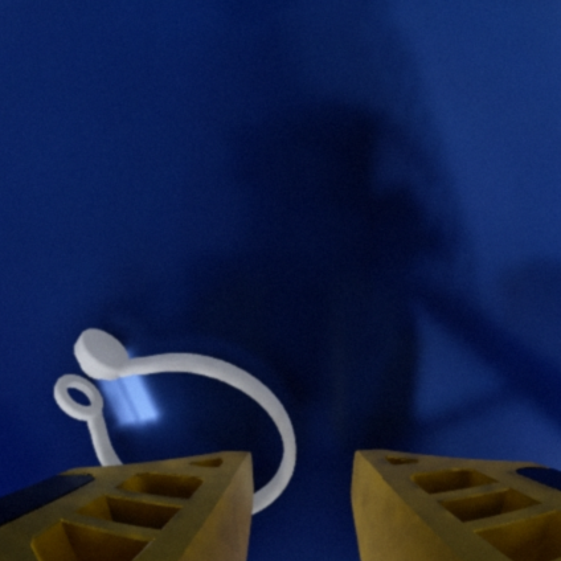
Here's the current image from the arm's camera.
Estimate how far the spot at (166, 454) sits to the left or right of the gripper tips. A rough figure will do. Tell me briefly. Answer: About 3 cm left, I think.
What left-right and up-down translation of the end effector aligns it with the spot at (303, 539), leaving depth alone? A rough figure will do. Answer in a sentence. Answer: That's 0 cm right and 3 cm down.
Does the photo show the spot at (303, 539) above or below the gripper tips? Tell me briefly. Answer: In the photo, the spot at (303, 539) is below the gripper tips.
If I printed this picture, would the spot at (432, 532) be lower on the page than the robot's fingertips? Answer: Yes.
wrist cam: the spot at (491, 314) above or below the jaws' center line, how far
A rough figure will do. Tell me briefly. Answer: 3 cm up in the tool frame.
